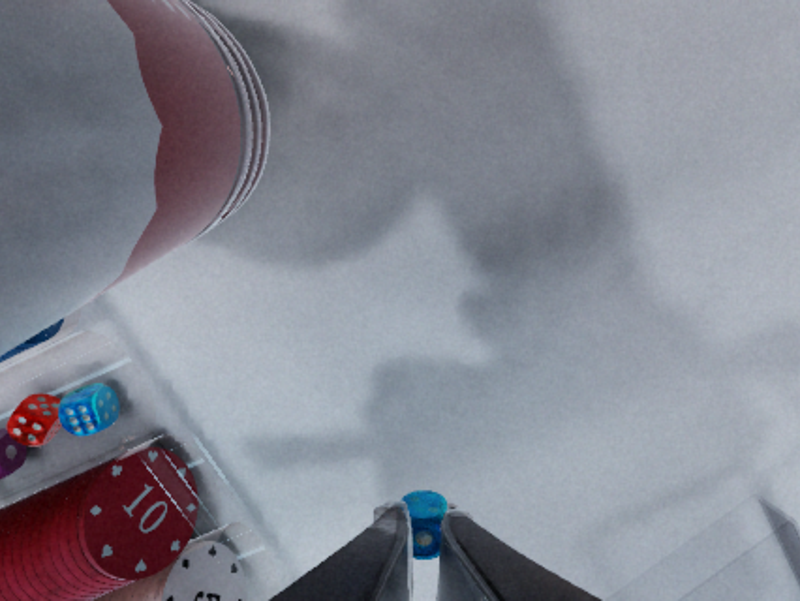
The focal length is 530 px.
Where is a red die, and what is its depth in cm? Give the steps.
Pixel: (27, 419)
Edges: (15, 408), (57, 429)
Size in pixels = sqrt((57 - 15)**2 + (429 - 408)**2) = 47 px
Real size ~ 1.4 cm
Depth = focal length * real size / size in pixels = 530 * 1.4 / 47 = 15.8 cm
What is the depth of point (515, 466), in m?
0.19
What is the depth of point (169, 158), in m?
0.08
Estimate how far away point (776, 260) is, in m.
0.17
